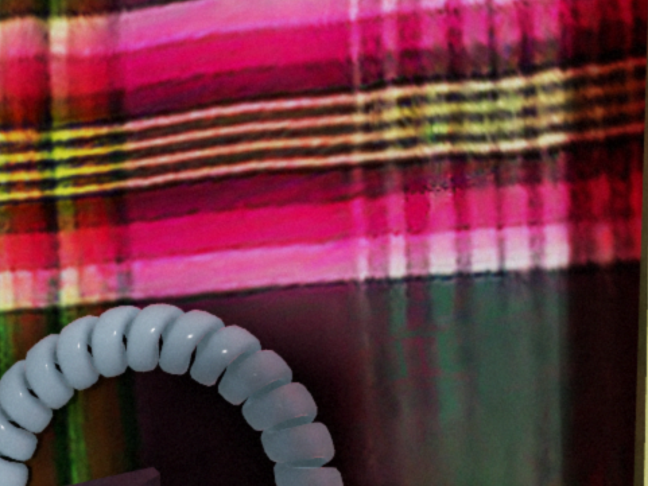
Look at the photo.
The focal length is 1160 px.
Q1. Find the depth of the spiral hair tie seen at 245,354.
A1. That's 15.5 cm.

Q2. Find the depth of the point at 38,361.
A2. That's 15.4 cm.

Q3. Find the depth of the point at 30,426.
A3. That's 15.6 cm.

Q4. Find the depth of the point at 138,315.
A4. That's 15.2 cm.

